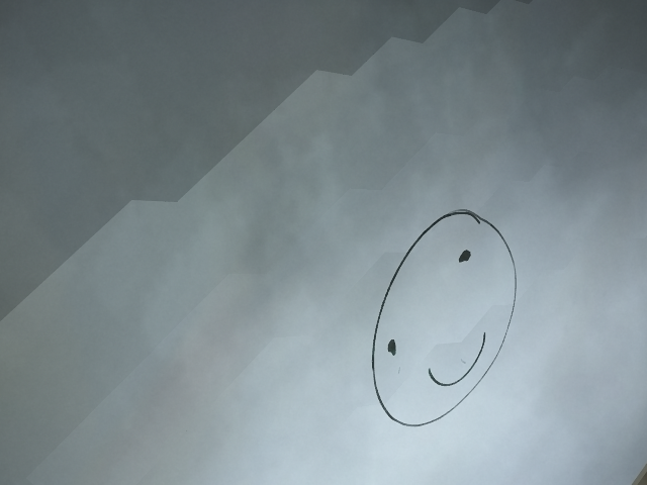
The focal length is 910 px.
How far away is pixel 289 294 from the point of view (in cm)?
71.9

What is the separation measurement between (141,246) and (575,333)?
0.552 metres

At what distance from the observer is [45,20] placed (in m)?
0.544

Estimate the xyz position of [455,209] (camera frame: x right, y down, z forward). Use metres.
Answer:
(0.118, -0.029, 0.819)

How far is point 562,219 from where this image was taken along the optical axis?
0.927 metres

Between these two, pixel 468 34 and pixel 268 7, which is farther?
pixel 468 34

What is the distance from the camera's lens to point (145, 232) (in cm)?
62.2

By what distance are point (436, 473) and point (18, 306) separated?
47.8 cm

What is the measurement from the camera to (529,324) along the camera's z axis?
3.065 ft

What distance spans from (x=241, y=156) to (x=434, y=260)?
0.782ft

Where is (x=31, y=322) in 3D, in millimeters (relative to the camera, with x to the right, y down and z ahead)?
(-188, 52, 585)

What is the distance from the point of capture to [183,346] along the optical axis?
2.183 feet

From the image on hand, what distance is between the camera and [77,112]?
57.0 centimetres

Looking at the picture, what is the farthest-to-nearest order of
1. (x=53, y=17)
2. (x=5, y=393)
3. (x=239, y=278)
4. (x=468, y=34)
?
(x=468, y=34), (x=239, y=278), (x=5, y=393), (x=53, y=17)

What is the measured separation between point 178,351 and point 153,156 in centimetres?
14.7

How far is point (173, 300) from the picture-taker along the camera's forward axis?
65.0 centimetres

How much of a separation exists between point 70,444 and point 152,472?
76 millimetres

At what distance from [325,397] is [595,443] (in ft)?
1.485

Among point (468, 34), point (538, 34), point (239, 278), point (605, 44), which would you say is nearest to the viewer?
point (239, 278)

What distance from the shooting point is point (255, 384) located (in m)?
0.719

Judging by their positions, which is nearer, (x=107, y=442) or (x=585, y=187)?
(x=107, y=442)

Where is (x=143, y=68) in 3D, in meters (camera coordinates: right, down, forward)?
(-0.117, -0.113, 0.592)

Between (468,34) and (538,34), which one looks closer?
(468,34)
